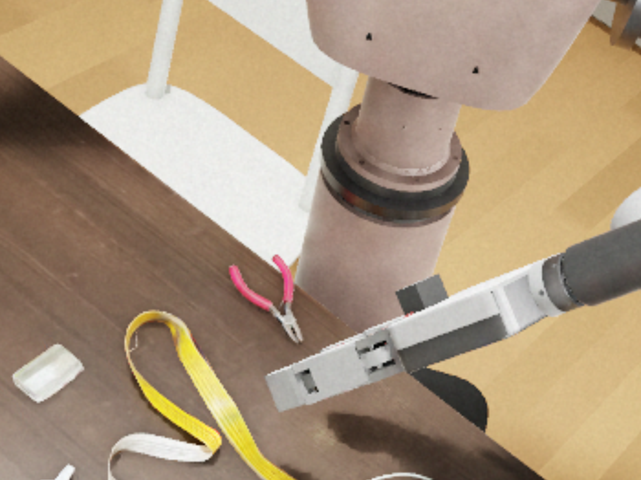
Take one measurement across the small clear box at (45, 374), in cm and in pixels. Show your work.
Physical size: about 5.7 cm
Edges: (23, 390), (73, 355)
Size in the image = sqrt((73 - 23)^2 + (390 - 355)^2) = 61 px
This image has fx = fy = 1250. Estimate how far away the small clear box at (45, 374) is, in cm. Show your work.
Distance from the camera = focal length * physical size / size in the image = 1250 * 5.7 / 61 = 116.8 cm
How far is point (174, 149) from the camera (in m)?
1.873
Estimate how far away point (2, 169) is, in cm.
134.4
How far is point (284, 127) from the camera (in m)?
2.643
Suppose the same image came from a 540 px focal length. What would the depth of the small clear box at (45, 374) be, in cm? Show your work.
Distance from the camera = focal length * physical size / size in the image = 540 * 5.7 / 61 = 50.5 cm
